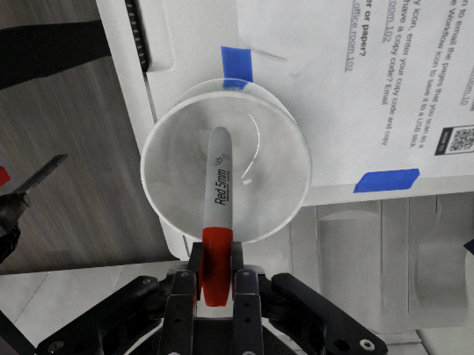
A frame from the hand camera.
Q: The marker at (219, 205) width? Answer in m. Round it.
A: 0.02 m wide.
